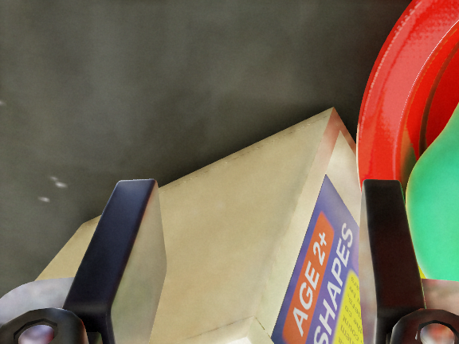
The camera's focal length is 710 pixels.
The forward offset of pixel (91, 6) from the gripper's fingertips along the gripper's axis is 17cm.
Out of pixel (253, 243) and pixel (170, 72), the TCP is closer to pixel (253, 243).
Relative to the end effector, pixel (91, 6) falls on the left.
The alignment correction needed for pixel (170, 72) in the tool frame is 5cm left and 4cm down.
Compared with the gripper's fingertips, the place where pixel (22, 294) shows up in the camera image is lower.
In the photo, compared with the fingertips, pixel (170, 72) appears higher.
